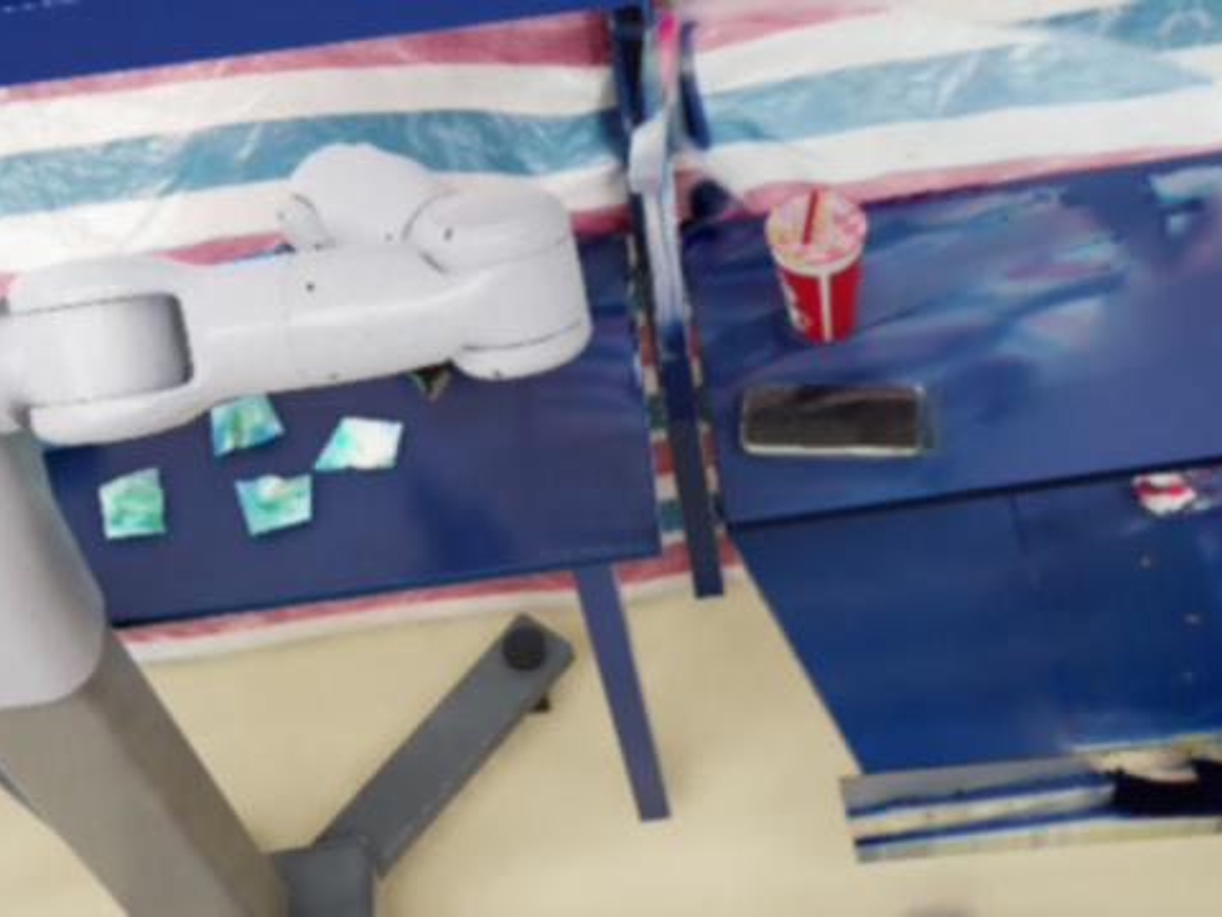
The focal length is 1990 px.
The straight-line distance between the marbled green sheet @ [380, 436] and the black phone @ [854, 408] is 0.5 m.
